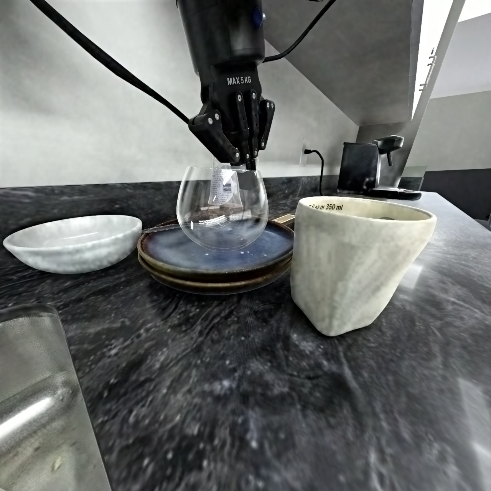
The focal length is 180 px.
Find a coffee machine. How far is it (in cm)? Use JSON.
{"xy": [362, 172], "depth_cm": 100.8}
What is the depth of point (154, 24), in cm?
30.5
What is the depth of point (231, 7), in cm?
13.9
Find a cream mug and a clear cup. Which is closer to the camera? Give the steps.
Cream mug: pixel (360, 251), depth ≈ 11.2 cm
Clear cup: pixel (226, 205), depth ≈ 18.0 cm
Comparison: 11.2 < 18.0
Closer: cream mug
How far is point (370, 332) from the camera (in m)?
0.165
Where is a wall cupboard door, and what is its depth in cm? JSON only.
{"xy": [428, 10], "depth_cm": 43.8}
